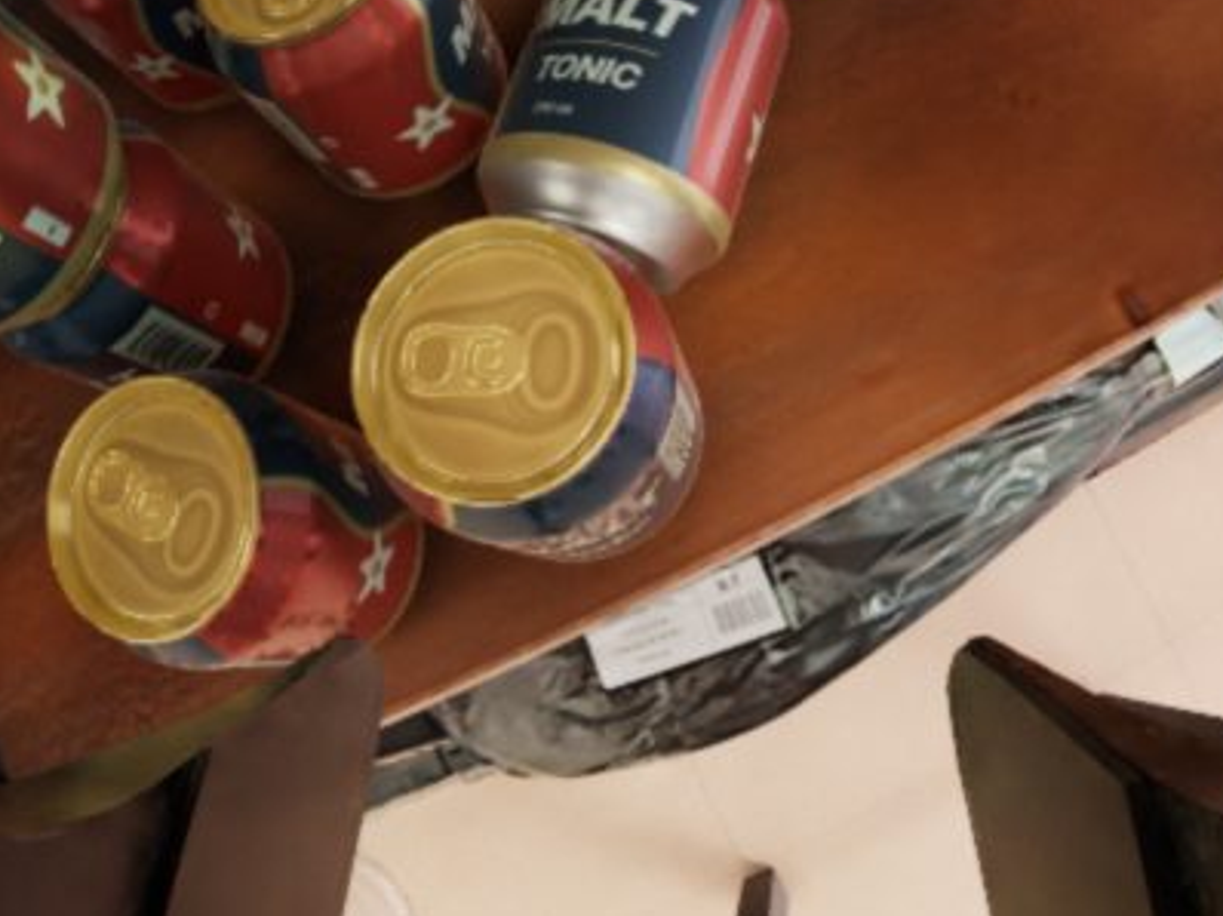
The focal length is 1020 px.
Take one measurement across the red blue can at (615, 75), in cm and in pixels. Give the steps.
True span ≈ 6.0 cm
Endpoints: (528, 41), (758, 133)
Span in pixels = √((758 - 528)² + (133 - 41)²) = 248 px
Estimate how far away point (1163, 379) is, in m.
0.674
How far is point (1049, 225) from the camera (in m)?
0.269
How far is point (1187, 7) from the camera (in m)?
0.280
